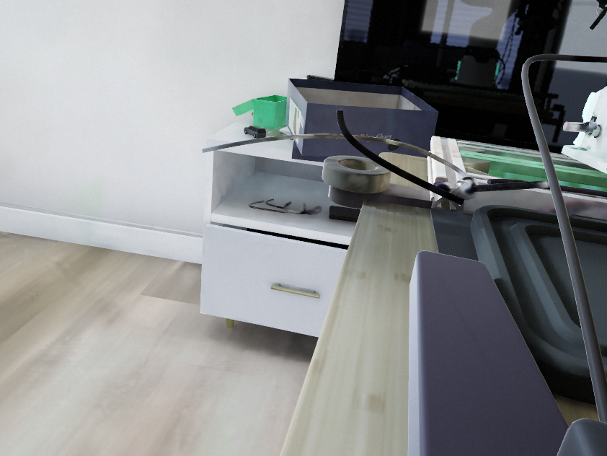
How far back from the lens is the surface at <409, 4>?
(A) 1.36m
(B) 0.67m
A
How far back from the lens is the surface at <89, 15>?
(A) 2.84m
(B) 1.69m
B
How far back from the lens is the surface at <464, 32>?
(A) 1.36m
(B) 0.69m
A
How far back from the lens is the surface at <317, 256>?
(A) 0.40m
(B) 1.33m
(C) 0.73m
B
